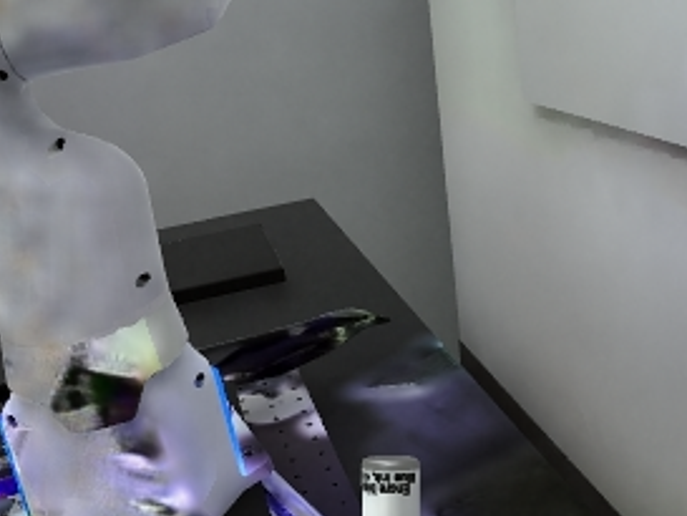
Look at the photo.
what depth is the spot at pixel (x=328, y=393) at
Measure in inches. approximately 31.2in
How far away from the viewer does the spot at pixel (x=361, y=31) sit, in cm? approximately 201.3cm
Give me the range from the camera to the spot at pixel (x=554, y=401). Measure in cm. approximately 169.2cm
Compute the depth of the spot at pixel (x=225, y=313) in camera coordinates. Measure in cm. approximately 103.6cm
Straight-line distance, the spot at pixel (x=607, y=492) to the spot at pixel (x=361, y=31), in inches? approximately 48.9in
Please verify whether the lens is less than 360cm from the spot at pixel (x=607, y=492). yes
